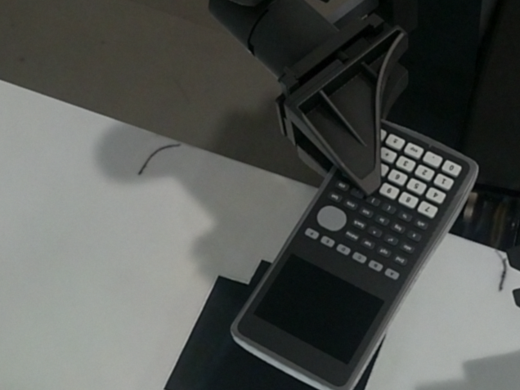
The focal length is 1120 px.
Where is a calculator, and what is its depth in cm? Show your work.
Pixel: (381, 241)
Edge pixels: (283, 371), (425, 136)
Size in the image = sqrt((425 - 283)^2 + (371 - 136)^2) = 275 px
Physical size: about 18.8 cm
Depth = focal length * physical size / size in the image = 1120 * 18.8 / 275 = 76.6 cm
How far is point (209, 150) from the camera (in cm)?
186.1
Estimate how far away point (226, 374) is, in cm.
87.8
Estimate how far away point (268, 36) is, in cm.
80.9
